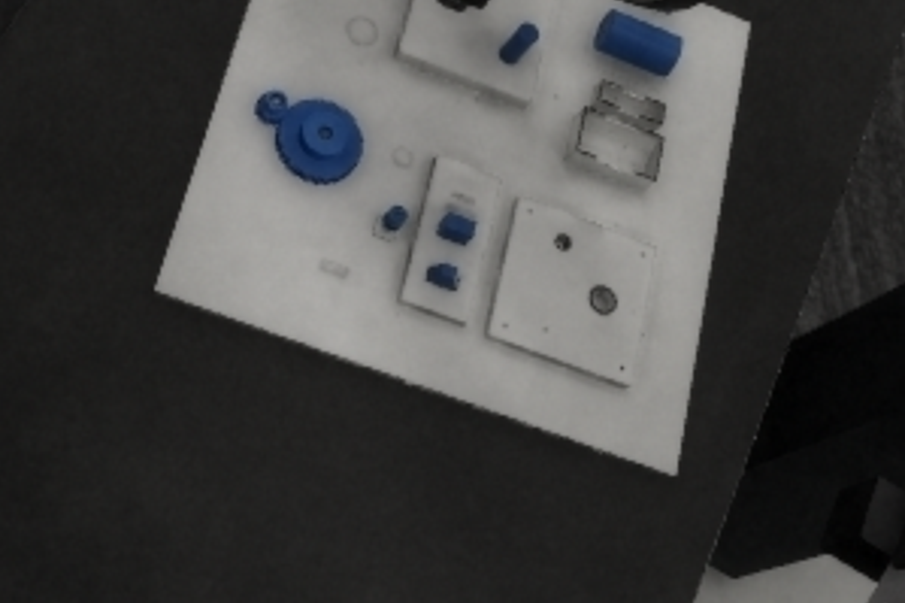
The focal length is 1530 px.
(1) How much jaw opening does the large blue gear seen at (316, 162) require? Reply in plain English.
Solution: Best guess: 6.2 centimetres.
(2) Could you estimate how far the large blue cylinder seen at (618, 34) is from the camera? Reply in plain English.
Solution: It's roughly 113.9 centimetres from the lens.
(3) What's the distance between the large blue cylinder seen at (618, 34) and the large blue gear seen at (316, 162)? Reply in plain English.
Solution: Roughly 26.1 centimetres in a straight line.
